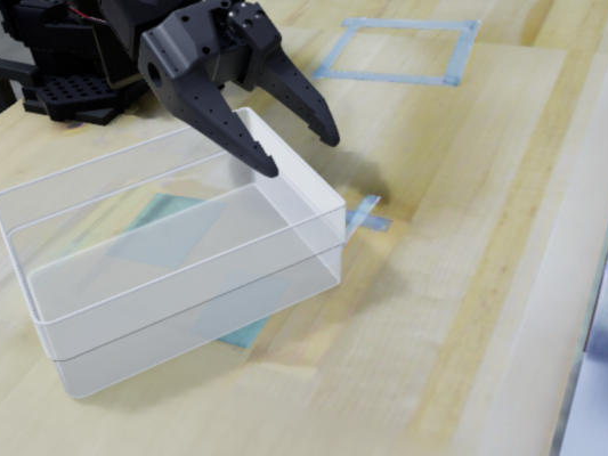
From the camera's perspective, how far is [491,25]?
622 millimetres

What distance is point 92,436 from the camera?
1.160 ft

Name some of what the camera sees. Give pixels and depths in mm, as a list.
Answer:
- translucent plastic bin [136,244]: 455 mm

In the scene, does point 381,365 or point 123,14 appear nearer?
point 381,365

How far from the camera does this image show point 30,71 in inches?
23.25

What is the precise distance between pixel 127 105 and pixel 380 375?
31.7 cm

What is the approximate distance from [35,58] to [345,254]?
1.046 ft

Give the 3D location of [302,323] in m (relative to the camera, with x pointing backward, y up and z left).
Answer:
(-0.393, -0.047, 0.001)

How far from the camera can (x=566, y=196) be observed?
0.446 metres

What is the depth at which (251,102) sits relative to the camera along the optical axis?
574 mm

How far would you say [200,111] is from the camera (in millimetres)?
414

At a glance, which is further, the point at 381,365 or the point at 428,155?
the point at 428,155

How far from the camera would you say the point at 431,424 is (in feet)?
1.106

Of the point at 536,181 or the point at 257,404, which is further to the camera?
the point at 536,181

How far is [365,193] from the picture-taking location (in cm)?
47.1

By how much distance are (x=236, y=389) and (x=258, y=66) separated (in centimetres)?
17.8

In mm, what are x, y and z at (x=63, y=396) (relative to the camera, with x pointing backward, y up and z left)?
(-374, -79, 113)

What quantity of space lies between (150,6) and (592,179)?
0.265 m
